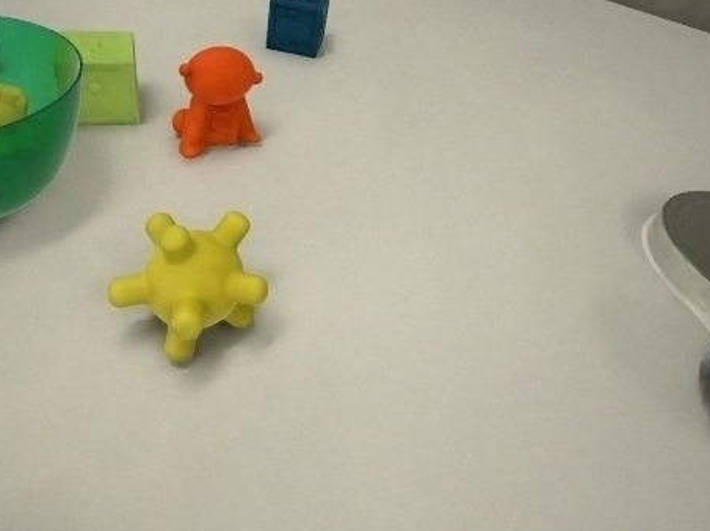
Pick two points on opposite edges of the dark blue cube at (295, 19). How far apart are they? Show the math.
Physical size ≈ 6.1 cm
Edge pixels: (268, 14), (325, 26)
Size in the image = √((325 - 268)² + (26 - 14)²) = 58 px
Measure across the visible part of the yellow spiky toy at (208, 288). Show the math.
Physical size ≈ 7.2 cm
Edge pixels: (145, 229), (247, 325)
Size in the image = √((247 - 145)² + (325 - 229)²) = 140 px
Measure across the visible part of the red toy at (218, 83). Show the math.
Physical size ≈ 7.6 cm
Edge pixels: (215, 145), (220, 45)
Size in the image = √((220 - 215)² + (145 - 45)²) = 100 px
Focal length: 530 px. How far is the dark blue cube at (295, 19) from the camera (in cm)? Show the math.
Depth = focal length × physical size / size in the image = 530 × 6.1 / 58 = 55.7 cm
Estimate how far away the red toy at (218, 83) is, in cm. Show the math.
Depth = focal length × physical size / size in the image = 530 × 7.6 / 100 = 40.3 cm
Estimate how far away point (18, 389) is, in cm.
24.1
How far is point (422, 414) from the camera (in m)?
0.259
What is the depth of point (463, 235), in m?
0.367
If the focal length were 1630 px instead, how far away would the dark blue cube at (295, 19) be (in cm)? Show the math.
Depth = focal length × physical size / size in the image = 1630 × 6.1 / 58 = 171.4 cm
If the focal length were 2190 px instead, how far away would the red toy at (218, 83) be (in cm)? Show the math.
Depth = focal length × physical size / size in the image = 2190 × 7.6 / 100 = 166.4 cm
